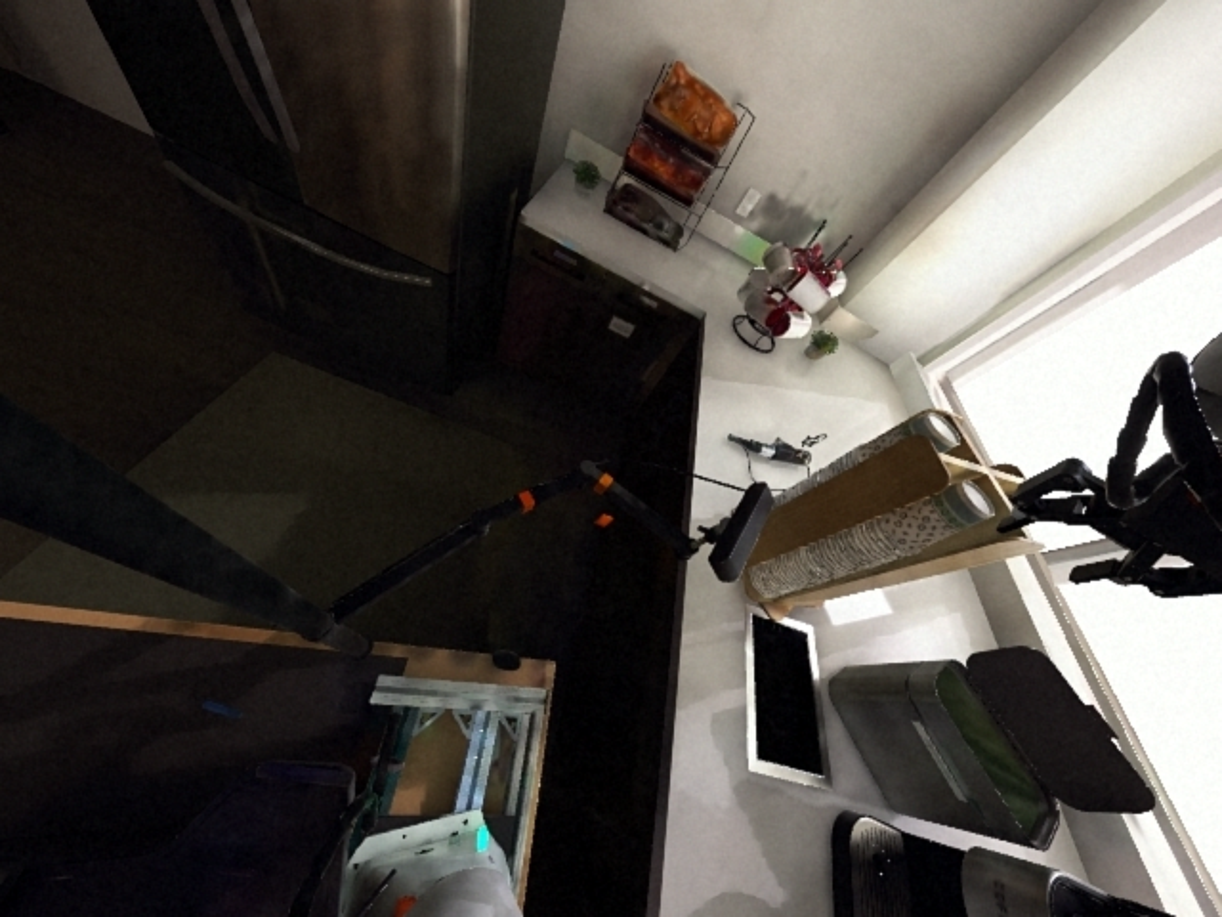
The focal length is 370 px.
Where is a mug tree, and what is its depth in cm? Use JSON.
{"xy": [804, 285], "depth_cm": 117.7}
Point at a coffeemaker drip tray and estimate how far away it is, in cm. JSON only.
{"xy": [875, 877], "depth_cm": 60.2}
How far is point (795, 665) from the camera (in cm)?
83.6
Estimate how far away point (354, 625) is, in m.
1.227
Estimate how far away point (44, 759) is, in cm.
44.8
